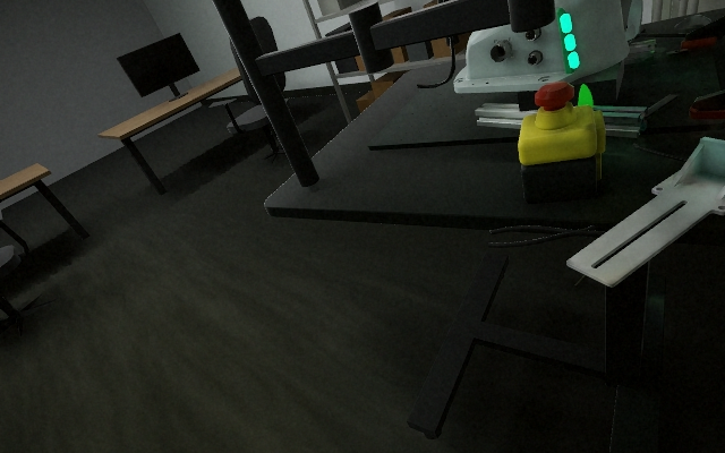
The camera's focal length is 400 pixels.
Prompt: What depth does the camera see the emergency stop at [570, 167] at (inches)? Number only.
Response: 14.9

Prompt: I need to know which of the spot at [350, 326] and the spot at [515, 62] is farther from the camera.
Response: spot at [350, 326]

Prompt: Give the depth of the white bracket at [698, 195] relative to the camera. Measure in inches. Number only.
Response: 13.6

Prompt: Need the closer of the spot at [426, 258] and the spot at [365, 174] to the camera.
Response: spot at [365, 174]

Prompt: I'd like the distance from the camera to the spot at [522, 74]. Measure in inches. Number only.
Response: 20.7

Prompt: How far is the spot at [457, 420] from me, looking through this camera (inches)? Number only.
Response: 42.4

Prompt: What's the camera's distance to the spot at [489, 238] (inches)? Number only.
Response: 64.3

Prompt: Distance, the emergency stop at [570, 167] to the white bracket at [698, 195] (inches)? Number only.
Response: 4.1

